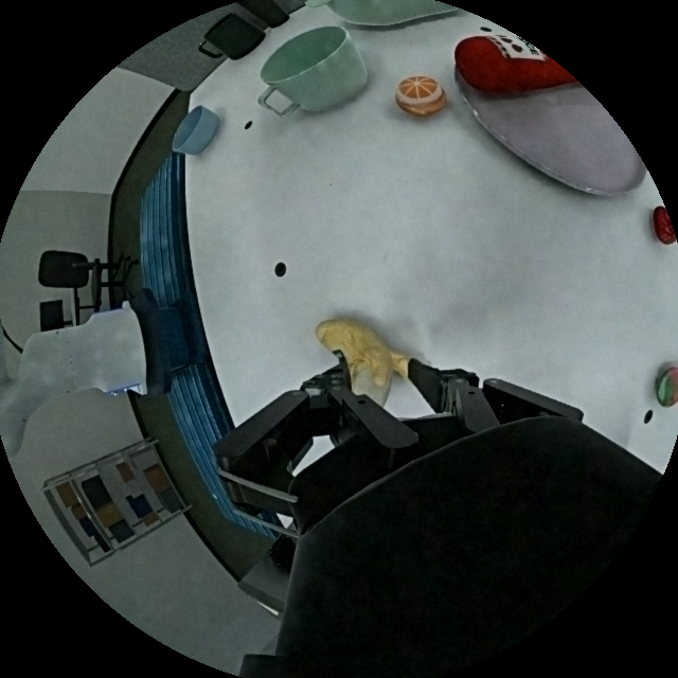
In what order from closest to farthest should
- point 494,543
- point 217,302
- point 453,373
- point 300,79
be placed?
point 494,543, point 453,373, point 300,79, point 217,302

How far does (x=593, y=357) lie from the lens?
6.01 inches

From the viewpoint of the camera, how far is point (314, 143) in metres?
0.250

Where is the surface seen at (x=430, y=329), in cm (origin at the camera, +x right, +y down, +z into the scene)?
(9.2, -0.9, 23.3)

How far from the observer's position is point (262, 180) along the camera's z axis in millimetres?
294

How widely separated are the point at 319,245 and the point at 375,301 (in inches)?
3.76

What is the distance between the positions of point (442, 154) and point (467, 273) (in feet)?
0.448

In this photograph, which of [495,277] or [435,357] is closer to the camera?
[495,277]

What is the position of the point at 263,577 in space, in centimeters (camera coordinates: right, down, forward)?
(-7.8, 24.6, 15.4)

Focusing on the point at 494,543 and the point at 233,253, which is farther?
the point at 233,253

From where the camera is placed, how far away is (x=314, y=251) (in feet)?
0.904

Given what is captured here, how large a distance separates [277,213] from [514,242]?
0.287 m

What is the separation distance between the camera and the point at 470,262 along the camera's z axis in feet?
0.669

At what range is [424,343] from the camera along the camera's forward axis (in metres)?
0.238

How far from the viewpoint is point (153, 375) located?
366 mm

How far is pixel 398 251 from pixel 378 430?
212mm

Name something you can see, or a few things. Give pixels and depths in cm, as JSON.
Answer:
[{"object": "orange", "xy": [422, 100], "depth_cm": 15.5}, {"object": "green mug", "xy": [324, 74], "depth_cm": 15.7}]

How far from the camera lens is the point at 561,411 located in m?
0.063
